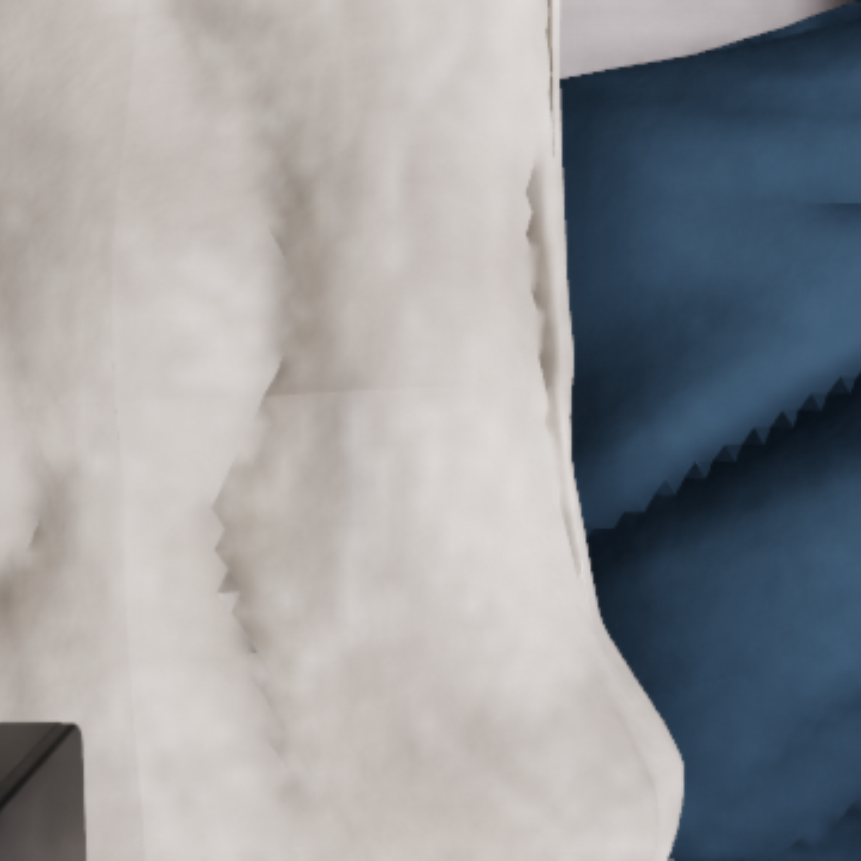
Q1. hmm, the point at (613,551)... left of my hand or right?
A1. right

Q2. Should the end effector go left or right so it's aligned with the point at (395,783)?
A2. left

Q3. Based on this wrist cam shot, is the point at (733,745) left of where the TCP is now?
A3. nope

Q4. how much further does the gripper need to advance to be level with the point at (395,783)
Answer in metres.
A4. 0.023

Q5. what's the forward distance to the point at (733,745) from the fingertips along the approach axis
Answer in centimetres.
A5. 5.9

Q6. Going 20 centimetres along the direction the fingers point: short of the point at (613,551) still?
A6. nope

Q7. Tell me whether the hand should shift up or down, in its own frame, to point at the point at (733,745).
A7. down

